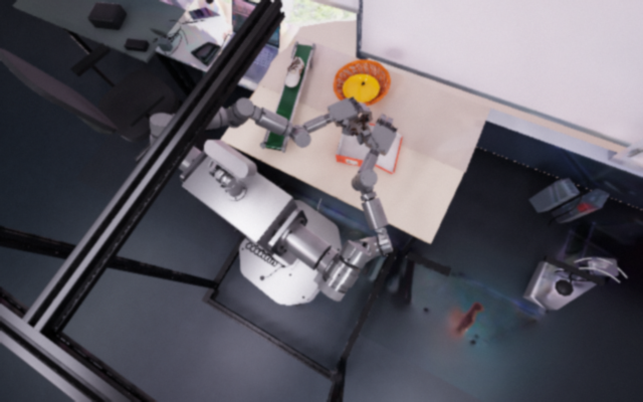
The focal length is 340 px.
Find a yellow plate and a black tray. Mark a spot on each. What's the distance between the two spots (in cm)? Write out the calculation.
Yellow plate: at (349, 90), depth ≈ 185.4 cm
Black tray: at (213, 50), depth ≈ 218.5 cm
Gap in the image plane ≈ 93.4 cm
Depth gap = 218.5 − 185.4 = 33.1 cm
Total distance = √(gap in the image plane² + depth gap²) = √(93.4² + 33.1²) = 99.1 cm
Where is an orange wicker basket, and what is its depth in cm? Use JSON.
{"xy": [339, 94], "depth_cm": 178.2}
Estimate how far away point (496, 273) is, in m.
2.178
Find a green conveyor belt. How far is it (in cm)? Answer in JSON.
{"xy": [285, 111], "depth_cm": 178.1}
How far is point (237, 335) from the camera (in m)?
2.187
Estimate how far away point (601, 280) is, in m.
1.989
